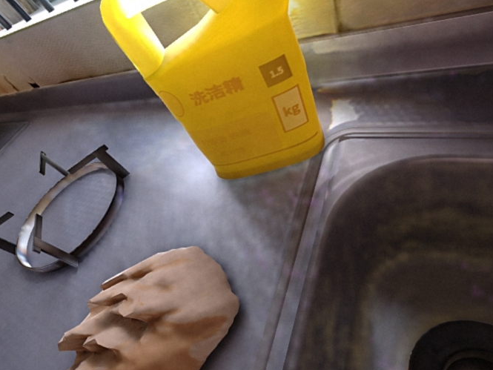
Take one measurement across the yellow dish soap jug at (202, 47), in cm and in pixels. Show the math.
Physical size ≈ 14.2 cm
Opposite edges: (144, 80), (289, 0)
Size in pixels = √((289 − 144)² + (80 − 0)²) = 166 px
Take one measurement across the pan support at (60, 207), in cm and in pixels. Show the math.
Physical size ≈ 21.0 cm
Opposite edges: (17, 260), (108, 149)
Size in pixels = √((108 − 17)² + (260 − 149)²) = 144 px
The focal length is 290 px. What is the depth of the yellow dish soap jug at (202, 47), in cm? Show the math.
Depth = focal length × physical size / size in pixels = 290 × 14.2 / 166 = 24.8 cm
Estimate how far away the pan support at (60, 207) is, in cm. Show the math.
Depth = focal length × physical size / size in pixels = 290 × 21.0 / 144 = 42.3 cm
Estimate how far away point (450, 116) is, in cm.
29.9
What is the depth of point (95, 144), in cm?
57.3
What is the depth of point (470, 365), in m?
0.32
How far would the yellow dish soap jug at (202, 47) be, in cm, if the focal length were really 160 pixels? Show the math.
Depth = focal length × physical size / size in pixels = 160 × 14.2 / 166 = 13.7 cm
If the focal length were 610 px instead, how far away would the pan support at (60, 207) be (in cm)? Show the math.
Depth = focal length × physical size / size in pixels = 610 × 21.0 / 144 = 89.0 cm
